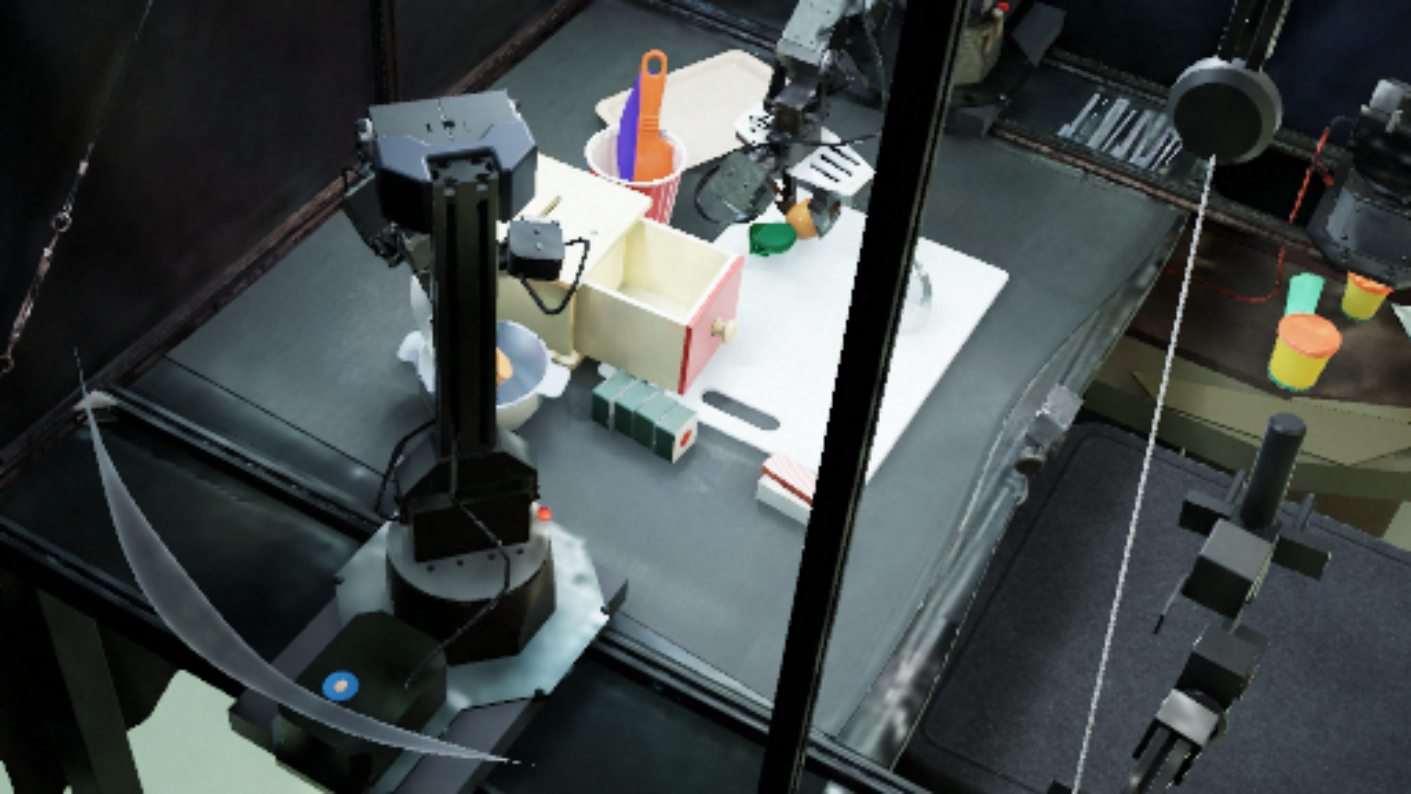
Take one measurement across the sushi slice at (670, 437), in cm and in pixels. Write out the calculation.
True size ≈ 5.4 cm
Edge pixels: (654, 454), (697, 412)
Size in the image = √((697 − 654)² + (454 − 412)²) = 60 px
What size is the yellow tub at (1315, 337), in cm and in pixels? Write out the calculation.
True size ≈ 8.8 cm
Edge pixels: (1295, 391), (1314, 314)
Size in the image = √((1314 − 1295)² + (391 − 314)²) = 79 px
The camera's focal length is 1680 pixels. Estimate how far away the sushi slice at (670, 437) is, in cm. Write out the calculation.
Distance from the camera = focal length × true size ÷ size in the image = 1680 × 5.4 ÷ 60 = 151.2 cm
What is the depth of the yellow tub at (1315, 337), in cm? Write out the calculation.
Distance from the camera = focal length × true size ÷ size in the image = 1680 × 8.8 ÷ 79 = 187.1 cm
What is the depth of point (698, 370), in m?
1.578
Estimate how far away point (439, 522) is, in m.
1.235
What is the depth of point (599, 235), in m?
1.558
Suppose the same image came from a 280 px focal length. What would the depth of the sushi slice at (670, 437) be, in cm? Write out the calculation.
Distance from the camera = focal length × true size ÷ size in the image = 280 × 5.4 ÷ 60 = 25.2 cm
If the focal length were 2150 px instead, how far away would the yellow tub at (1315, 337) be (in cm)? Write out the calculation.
Distance from the camera = focal length × true size ÷ size in the image = 2150 × 8.8 ÷ 79 = 239.5 cm
